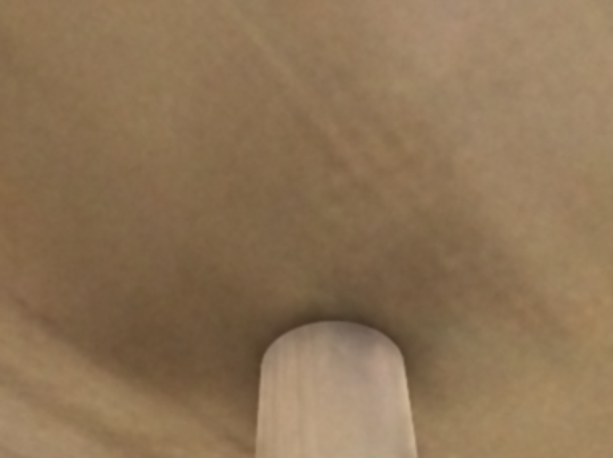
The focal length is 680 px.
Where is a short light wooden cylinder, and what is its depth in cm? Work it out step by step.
Pixel: (359, 421)
Opposite edges: (257, 435), (414, 435)
Span in pixels = 414 − 257 = 157 px
Actual span ≈ 2.8 cm
Distance = focal length × actual span / span in pixels = 680 × 2.8 / 157 = 12.1 cm
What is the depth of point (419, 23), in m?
0.092
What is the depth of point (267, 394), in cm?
12.5
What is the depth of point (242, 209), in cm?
11.3
